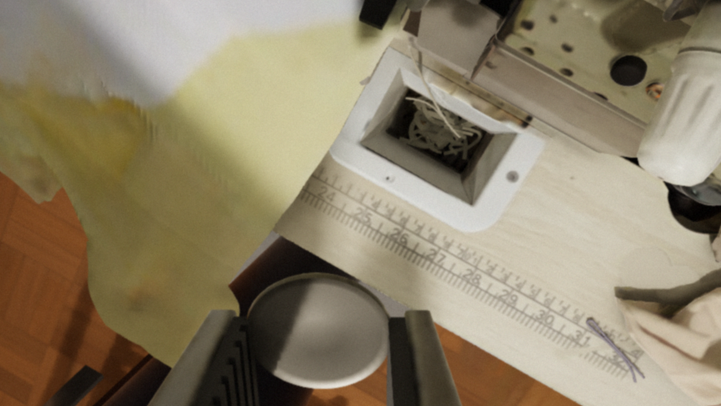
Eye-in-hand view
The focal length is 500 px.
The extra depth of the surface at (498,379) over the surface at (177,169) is 901 millimeters.
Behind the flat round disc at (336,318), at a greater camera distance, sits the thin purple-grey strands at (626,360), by 213 millimeters.
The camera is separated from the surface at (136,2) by 217 millimeters.
